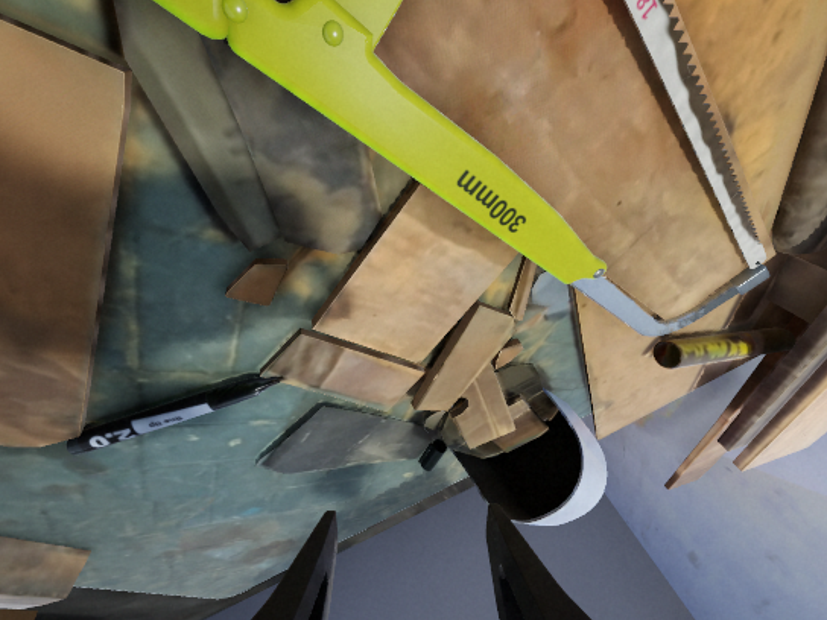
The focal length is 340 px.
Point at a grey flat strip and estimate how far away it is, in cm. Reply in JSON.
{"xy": [149, 41], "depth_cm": 10.2}
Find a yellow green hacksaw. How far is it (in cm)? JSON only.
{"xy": [323, 60], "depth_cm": 10.1}
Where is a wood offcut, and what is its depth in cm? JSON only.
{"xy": [468, 336], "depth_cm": 22.5}
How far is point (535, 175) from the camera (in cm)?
16.3
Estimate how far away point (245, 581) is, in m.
0.394
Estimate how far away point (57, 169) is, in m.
0.112
